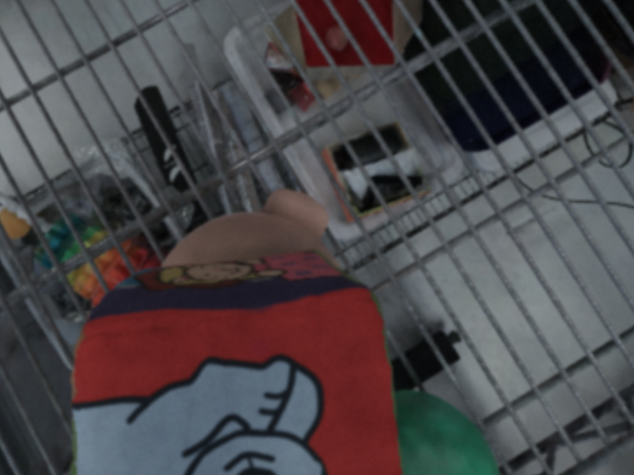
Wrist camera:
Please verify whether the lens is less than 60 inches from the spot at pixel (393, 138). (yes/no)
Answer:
Yes.
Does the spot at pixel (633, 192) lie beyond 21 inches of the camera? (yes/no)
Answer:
No.
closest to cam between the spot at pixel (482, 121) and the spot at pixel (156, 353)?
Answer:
spot at pixel (156, 353)
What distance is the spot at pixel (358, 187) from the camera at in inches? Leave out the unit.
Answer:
23.7
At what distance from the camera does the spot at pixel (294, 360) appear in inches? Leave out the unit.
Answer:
3.6
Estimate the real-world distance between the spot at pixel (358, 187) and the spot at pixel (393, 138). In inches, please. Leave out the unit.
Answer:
4.3
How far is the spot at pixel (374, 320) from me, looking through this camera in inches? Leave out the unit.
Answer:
3.9
